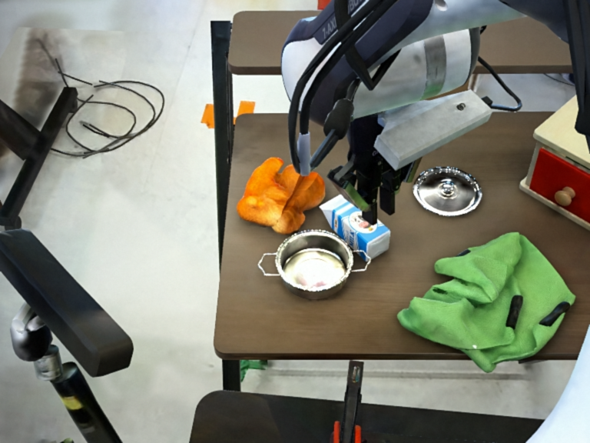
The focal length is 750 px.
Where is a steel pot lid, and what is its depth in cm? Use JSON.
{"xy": [434, 194], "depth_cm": 106.9}
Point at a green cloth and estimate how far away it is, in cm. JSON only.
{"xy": [495, 289], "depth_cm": 92.0}
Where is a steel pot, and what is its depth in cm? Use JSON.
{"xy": [329, 259], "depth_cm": 99.8}
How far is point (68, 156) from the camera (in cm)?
216.6
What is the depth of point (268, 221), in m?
1.015
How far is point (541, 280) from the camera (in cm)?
96.2
